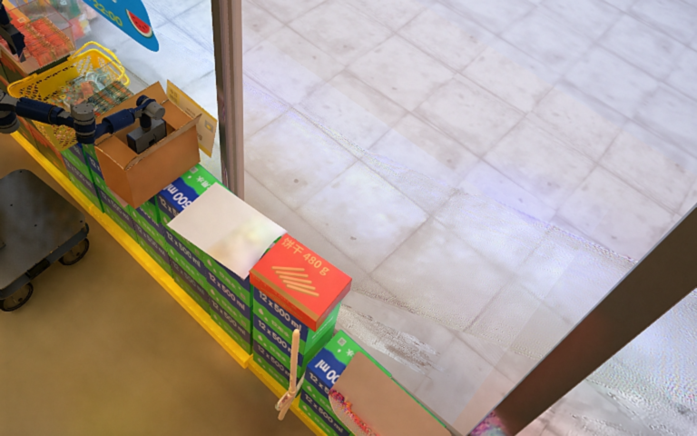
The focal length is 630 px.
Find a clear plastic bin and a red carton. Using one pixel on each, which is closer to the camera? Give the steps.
Clear plastic bin: at (39, 51), depth: about 279.5 cm
Red carton: at (295, 284), depth: about 232.5 cm
Compare the depths: 232.5 < 279.5
Closer: red carton
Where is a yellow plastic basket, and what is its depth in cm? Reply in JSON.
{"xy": [44, 85], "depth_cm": 293.4}
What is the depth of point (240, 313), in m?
2.79
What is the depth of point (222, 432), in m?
2.95
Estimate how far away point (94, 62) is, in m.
3.07
